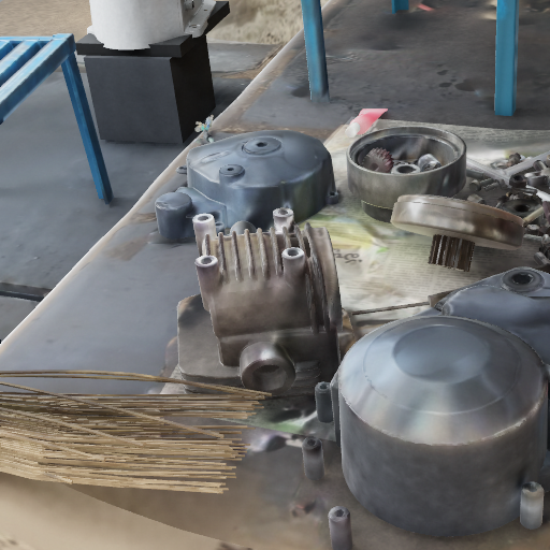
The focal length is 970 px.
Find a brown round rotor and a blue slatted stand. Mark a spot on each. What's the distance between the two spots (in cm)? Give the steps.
Brown round rotor: at (461, 237), depth: about 80.7 cm
Blue slatted stand: at (27, 70), depth: about 112.9 cm
Difference across the image: about 49.1 cm
Depth difference = 112.9 - 80.7 = 32.2 cm
Distance = sqrt(difference across the image^2 + depth difference^2) = sqrt(49.1^2 + 32.2^2) = 58.7 cm
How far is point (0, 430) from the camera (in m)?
0.635
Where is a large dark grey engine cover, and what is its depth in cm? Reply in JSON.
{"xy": [480, 427], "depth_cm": 56.0}
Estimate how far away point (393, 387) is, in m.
0.586
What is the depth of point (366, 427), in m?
0.580
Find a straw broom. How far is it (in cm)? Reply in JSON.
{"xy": [19, 413], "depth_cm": 64.7}
